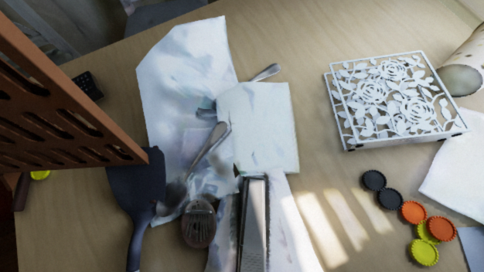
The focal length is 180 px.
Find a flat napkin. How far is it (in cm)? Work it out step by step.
Position in the image: (268, 110)
Endpoints: (225, 132), (295, 124)
Size in pixels = √((295 − 225)² + (132 − 124)²) = 70 px
Actual size ≈ 11.9 cm
Depth = focal length × actual size ÷ size in pixels = 180 × 11.9 ÷ 70 = 30.6 cm
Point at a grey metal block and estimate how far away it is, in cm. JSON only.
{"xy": [255, 246], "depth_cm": 21.7}
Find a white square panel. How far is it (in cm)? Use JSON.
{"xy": [359, 113], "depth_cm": 27.3}
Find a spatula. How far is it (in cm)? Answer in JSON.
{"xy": [131, 188], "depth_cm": 28.0}
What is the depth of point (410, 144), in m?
0.289
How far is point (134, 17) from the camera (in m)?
0.777
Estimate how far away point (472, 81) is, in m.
0.265
